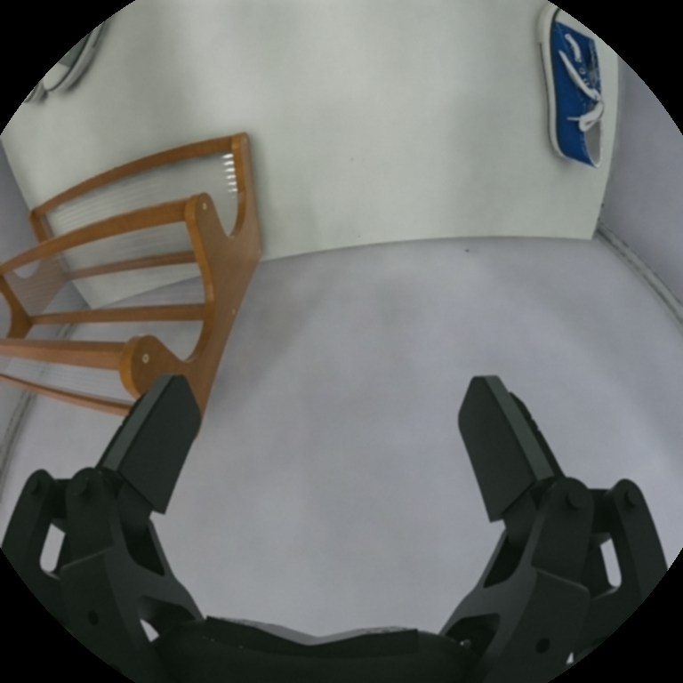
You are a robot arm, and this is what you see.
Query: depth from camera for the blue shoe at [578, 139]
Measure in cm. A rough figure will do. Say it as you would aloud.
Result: eighteen centimetres
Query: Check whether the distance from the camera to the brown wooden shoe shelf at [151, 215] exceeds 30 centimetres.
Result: no
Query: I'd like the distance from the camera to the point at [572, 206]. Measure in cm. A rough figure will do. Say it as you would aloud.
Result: thirty-one centimetres
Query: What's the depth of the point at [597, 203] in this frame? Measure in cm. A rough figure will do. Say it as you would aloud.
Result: twenty-nine centimetres
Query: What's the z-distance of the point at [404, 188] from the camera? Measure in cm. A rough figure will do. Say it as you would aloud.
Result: thirty-three centimetres
